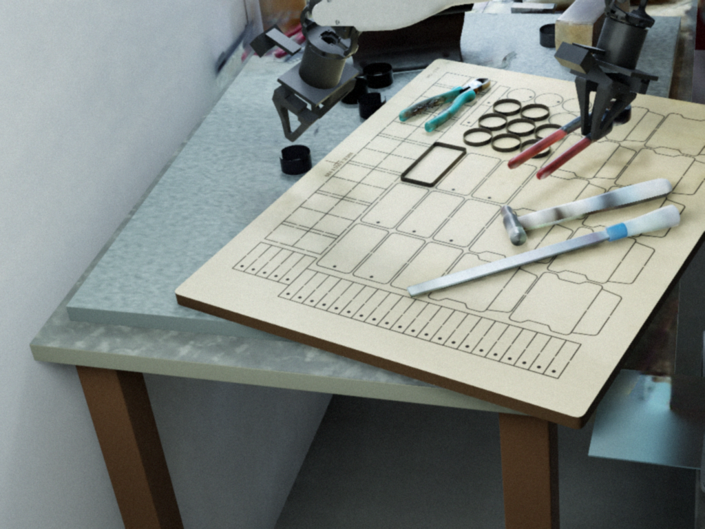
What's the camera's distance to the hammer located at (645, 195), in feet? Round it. 5 ft
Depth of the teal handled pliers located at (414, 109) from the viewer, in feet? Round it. 6 ft
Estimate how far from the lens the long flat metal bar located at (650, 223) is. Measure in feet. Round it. 5 ft
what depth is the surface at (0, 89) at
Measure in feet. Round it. 5 ft
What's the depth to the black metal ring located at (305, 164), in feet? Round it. 6 ft
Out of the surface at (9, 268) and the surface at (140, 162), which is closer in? the surface at (9, 268)
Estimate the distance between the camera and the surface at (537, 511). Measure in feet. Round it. 5 ft
